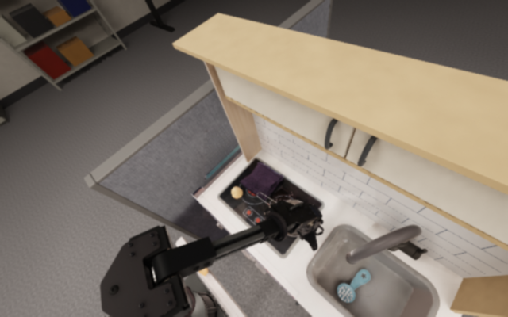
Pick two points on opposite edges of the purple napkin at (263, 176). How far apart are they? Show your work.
Actual size ~ 10.0 cm
Endpoints: (251, 192), (271, 168)
Apparent size = sqrt((271 - 251)**2 + (192 - 168)**2) = 31 px
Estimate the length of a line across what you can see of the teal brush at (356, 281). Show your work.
Actual size ~ 10.1 cm
Endpoints: (340, 298), (367, 271)
Apparent size = sqrt((367 - 340)**2 + (298 - 271)**2) = 38 px
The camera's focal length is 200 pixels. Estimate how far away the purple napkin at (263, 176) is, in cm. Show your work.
Depth = focal length * actual size / apparent size = 200 * 10.0 / 31 = 64.5 cm
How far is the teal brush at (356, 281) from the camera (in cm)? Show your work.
Depth = focal length * actual size / apparent size = 200 * 10.1 / 38 = 53.2 cm
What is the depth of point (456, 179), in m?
0.220
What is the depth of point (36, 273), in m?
1.339
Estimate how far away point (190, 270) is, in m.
0.245
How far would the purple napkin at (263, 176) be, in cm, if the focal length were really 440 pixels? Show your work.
Depth = focal length * actual size / apparent size = 440 * 10.0 / 31 = 141.9 cm
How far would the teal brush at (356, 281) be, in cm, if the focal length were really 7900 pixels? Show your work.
Depth = focal length * actual size / apparent size = 7900 * 10.1 / 38 = 2099.7 cm
